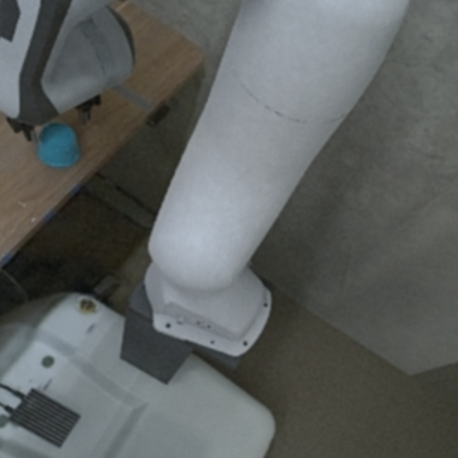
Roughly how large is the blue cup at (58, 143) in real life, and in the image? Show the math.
Actual size ≈ 7.9 cm
Edges: (58, 123), (58, 167)
Size in pixels = 167 − 123 = 44 px
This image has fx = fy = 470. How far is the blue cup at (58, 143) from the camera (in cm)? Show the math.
Depth = focal length × actual size ÷ size in pixels = 470 × 7.9 ÷ 44 = 84.4 cm
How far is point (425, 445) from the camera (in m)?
1.751
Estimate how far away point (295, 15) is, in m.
0.283
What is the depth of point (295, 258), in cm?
159.7
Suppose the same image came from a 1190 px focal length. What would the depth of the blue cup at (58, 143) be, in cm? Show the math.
Depth = focal length × actual size ÷ size in pixels = 1190 × 7.9 ÷ 44 = 213.7 cm
